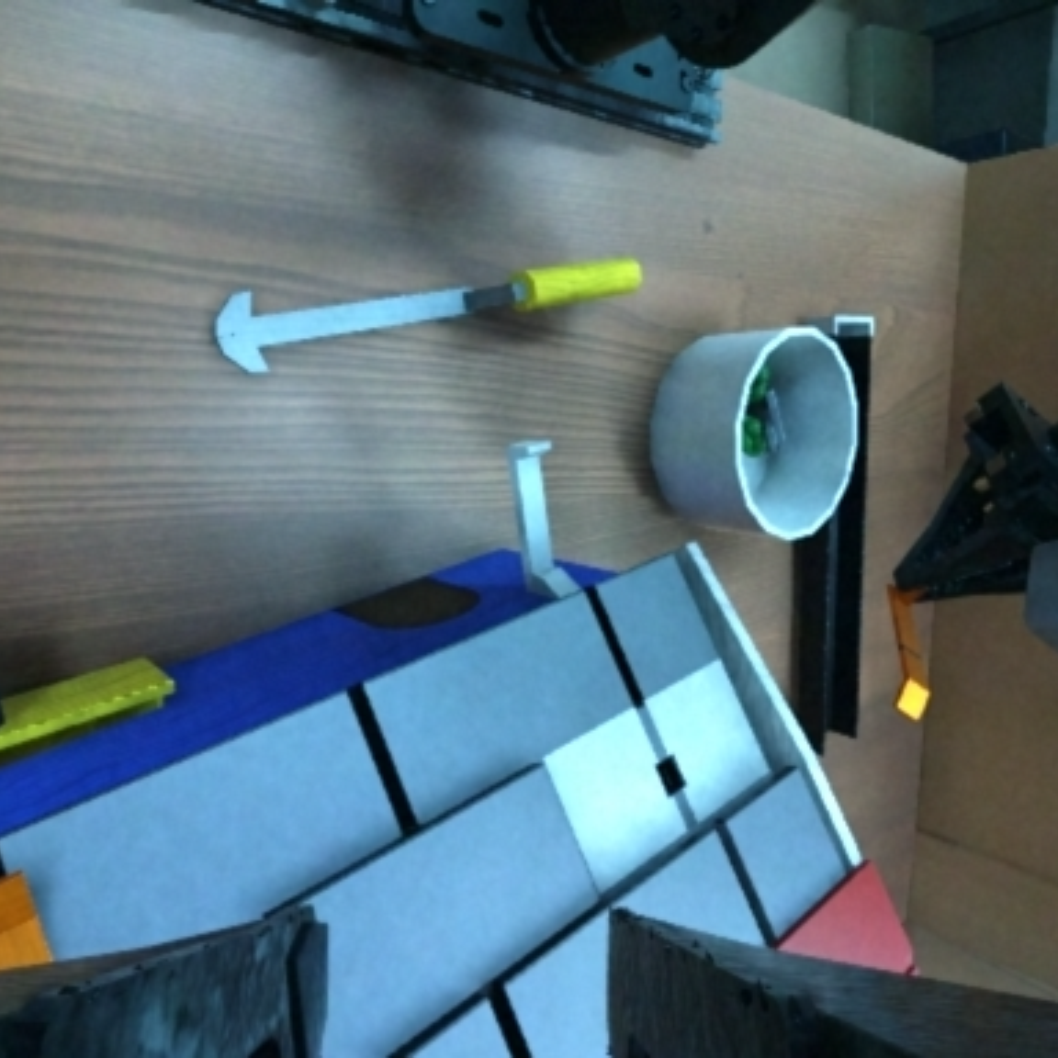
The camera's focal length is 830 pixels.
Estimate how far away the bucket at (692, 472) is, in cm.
54.8
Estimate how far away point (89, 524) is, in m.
0.36
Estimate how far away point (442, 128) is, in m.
0.45
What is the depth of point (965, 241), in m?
0.82
